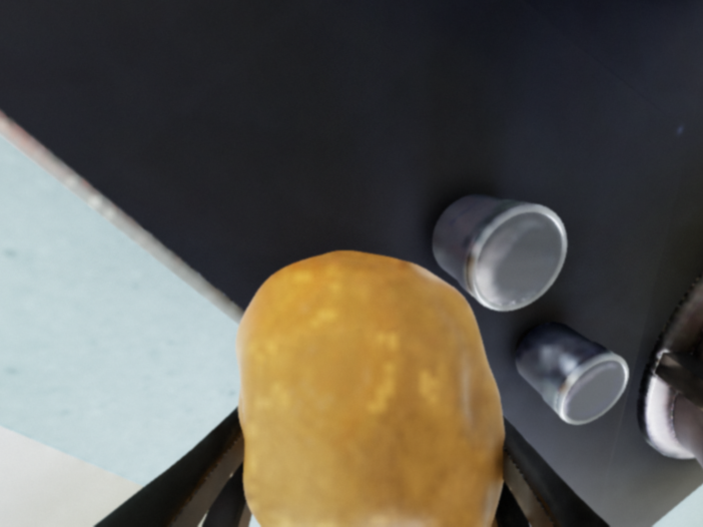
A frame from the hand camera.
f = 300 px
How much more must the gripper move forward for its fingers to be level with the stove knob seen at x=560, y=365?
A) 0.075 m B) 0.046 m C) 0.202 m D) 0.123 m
B) 0.046 m
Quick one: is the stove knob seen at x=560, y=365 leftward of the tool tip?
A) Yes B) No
B) No
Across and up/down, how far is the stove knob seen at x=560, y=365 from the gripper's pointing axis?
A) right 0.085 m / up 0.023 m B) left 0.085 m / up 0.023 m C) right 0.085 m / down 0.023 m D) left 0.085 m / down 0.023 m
C) right 0.085 m / down 0.023 m
